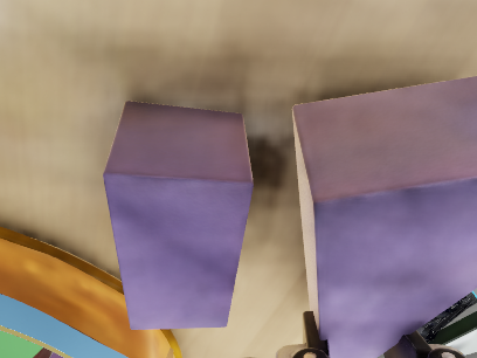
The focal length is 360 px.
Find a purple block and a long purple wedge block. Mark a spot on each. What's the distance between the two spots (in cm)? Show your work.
Purple block: pixel (153, 163), depth ≈ 9.2 cm
Long purple wedge block: pixel (431, 172), depth ≈ 7.6 cm
Gap across the image ≈ 6.5 cm
Depth gap = 9.2 - 7.6 = 1.6 cm
Distance = √(gap across the image² + depth gap²) = √(6.5² + 1.6²) = 6.7 cm
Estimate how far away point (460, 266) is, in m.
0.101
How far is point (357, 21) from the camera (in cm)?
10.4
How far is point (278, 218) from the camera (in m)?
0.159
